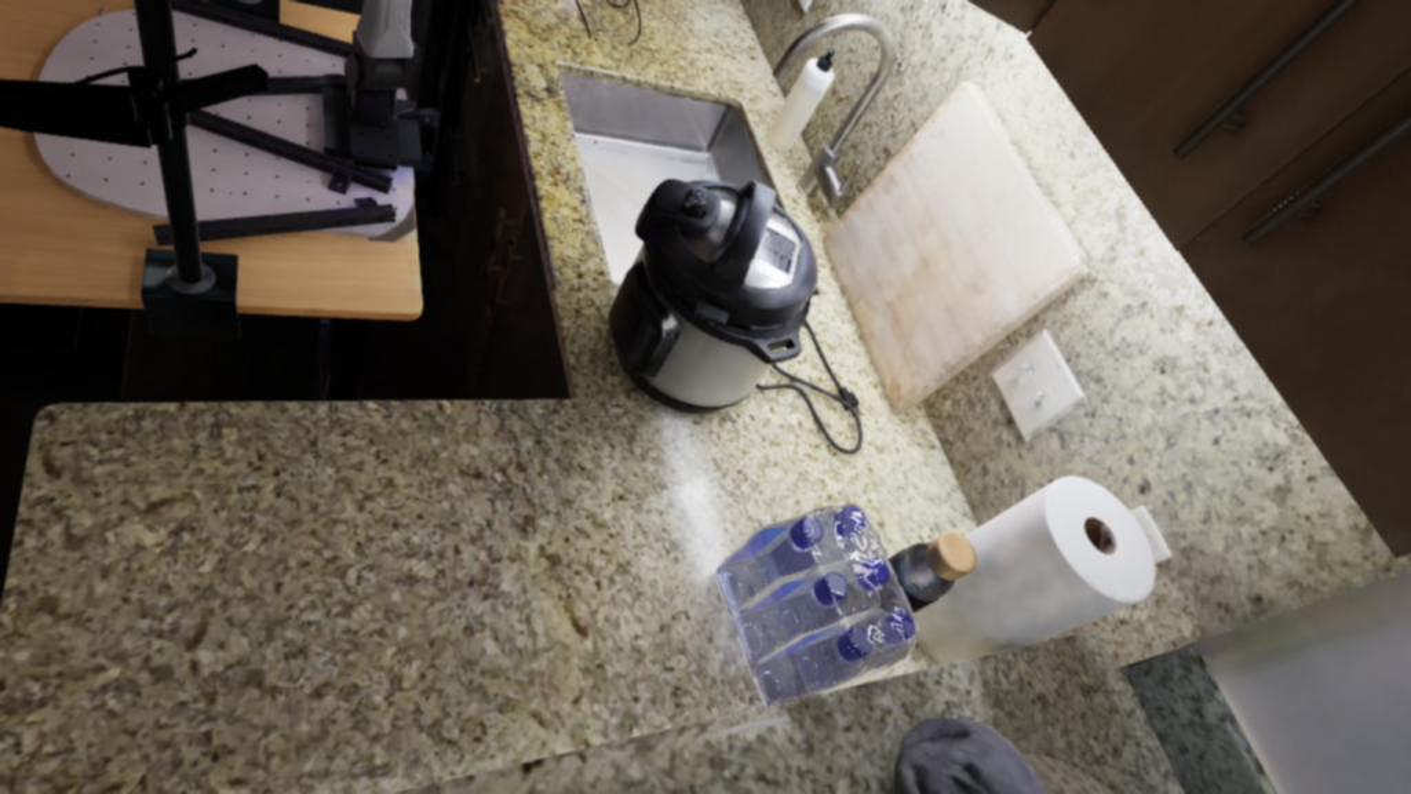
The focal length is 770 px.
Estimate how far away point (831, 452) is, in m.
1.170
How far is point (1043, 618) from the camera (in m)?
0.890
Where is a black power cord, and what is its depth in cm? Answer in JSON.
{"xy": [845, 397], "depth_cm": 122.4}
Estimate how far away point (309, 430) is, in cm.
87.1
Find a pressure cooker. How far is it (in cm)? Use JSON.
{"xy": [646, 306], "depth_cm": 96.2}
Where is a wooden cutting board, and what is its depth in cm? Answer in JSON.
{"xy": [948, 235], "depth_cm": 119.3}
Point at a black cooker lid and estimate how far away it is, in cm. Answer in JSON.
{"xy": [761, 275], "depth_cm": 94.6}
